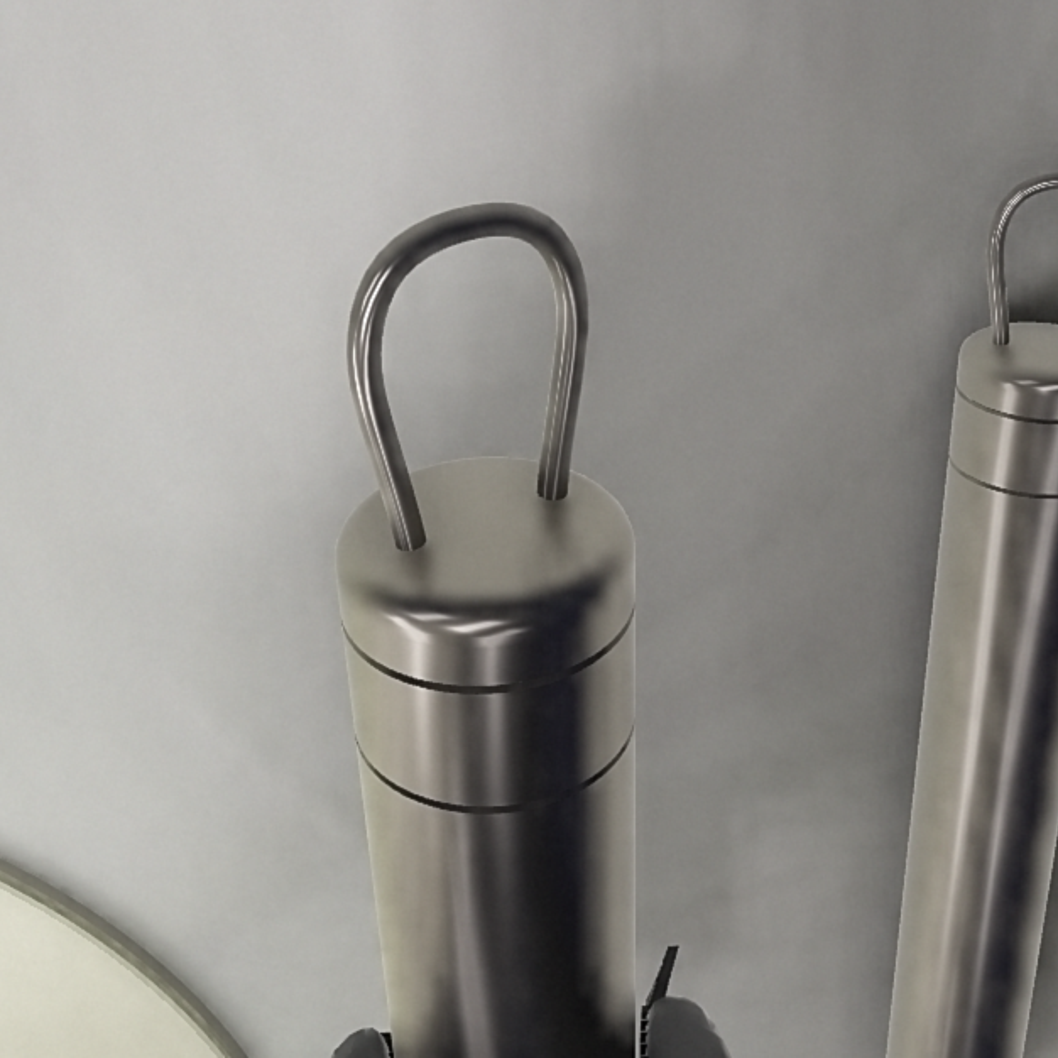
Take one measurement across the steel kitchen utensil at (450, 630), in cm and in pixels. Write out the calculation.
Actual size: about 1.4 cm
Edges: (343, 630), (635, 630)
Size in pixels = 635 - 343 = 292 px
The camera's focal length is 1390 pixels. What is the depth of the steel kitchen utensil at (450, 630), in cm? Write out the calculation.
Distance from the camera = focal length * actual size / size in pixels = 1390 * 1.4 / 292 = 6.7 cm
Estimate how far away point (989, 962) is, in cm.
15.0
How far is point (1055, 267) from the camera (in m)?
0.135
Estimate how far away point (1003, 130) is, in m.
0.130
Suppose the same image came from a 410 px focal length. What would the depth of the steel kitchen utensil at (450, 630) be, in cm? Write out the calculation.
Distance from the camera = focal length * actual size / size in pixels = 410 * 1.4 / 292 = 2.0 cm
